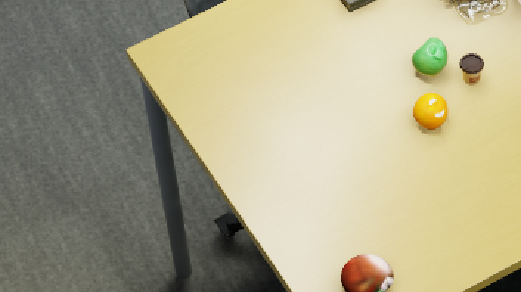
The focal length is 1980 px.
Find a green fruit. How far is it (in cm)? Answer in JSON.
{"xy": [430, 64], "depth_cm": 421.2}
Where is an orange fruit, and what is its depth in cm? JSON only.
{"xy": [430, 105], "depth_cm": 415.2}
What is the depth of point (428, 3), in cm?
438.0
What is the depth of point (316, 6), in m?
4.410
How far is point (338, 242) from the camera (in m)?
4.057
